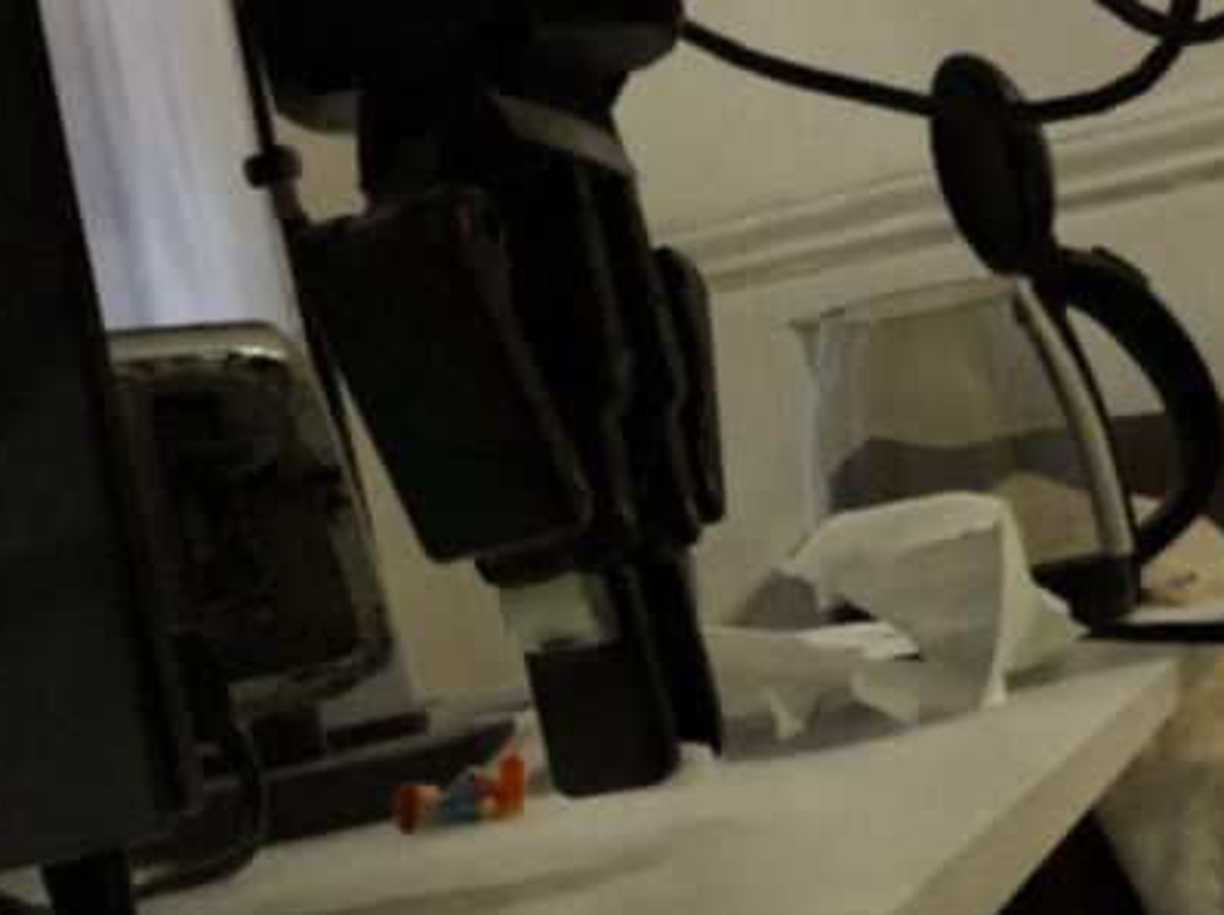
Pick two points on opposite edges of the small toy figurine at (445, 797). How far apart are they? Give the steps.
Actual size ≈ 3.5 cm
Opposite edges: (395, 806), (526, 783)
Size in the image = √((526 - 395)² + (806 - 783)²) = 133 px
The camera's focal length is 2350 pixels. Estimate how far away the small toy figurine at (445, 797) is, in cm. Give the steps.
Depth = focal length × actual size / size in the image = 2350 × 3.5 / 133 = 61.8 cm
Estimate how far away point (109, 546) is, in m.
0.466
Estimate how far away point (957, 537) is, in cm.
68.1
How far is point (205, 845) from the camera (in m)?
0.667
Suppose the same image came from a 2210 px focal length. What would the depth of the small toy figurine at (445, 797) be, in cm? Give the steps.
Depth = focal length × actual size / size in the image = 2210 × 3.5 / 133 = 58.2 cm
